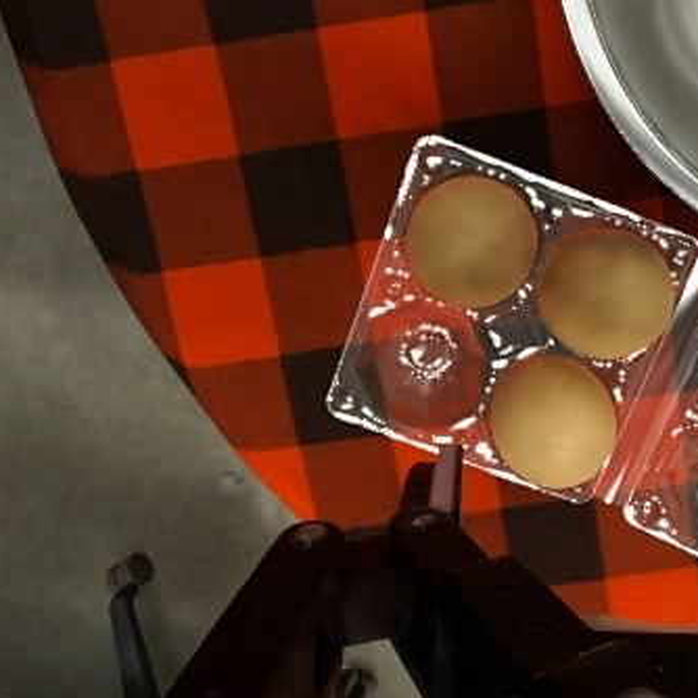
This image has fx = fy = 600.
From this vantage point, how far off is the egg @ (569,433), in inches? 7.0 inches.
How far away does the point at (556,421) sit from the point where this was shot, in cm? 17.9 centimetres.
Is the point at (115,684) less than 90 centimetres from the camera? No.
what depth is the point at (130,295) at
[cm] 26.8 centimetres.
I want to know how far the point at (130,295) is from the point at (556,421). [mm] 180 millimetres.
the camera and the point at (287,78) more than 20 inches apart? No.
